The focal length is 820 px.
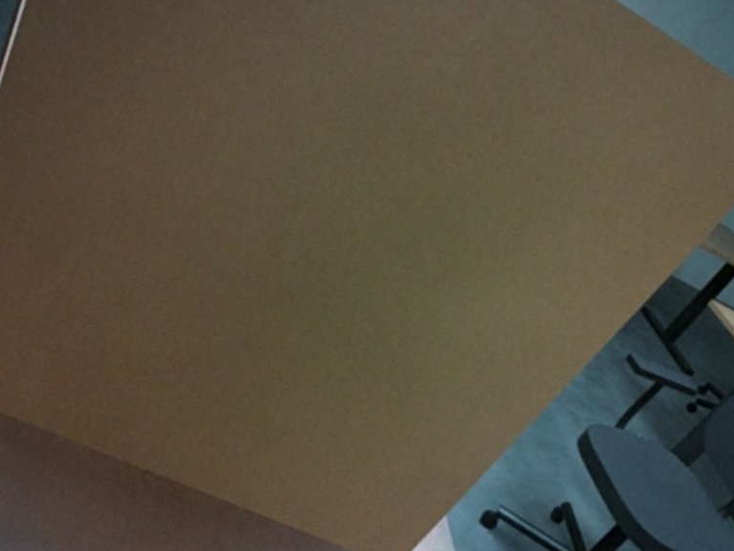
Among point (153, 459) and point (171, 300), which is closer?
point (171, 300)

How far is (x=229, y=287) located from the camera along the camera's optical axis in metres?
0.919

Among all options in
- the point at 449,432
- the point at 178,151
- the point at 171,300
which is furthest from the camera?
the point at 449,432

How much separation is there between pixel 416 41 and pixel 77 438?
636 millimetres

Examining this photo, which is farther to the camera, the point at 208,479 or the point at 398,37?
the point at 208,479

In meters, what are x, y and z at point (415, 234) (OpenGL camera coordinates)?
(0.053, 0.045, -0.892)

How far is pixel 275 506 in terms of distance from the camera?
3.566ft

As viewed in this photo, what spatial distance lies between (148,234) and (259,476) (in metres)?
0.364

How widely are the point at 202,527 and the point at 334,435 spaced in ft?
0.655

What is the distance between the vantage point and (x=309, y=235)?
889mm

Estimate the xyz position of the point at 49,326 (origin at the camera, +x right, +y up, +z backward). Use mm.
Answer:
(-363, -58, -938)

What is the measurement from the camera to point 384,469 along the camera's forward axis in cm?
106.0

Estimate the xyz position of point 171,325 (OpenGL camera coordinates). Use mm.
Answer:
(-224, -57, -942)

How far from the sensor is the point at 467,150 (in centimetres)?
84.6

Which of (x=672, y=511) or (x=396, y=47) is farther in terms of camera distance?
(x=672, y=511)

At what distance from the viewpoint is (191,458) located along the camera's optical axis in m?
1.042

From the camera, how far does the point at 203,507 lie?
1051mm

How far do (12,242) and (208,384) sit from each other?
27.4 centimetres

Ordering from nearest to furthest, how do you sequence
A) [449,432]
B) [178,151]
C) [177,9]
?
[177,9] → [178,151] → [449,432]

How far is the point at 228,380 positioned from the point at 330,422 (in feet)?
0.454

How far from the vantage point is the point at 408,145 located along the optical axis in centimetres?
84.1

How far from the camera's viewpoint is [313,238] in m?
0.891

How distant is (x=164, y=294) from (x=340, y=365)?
0.221 m
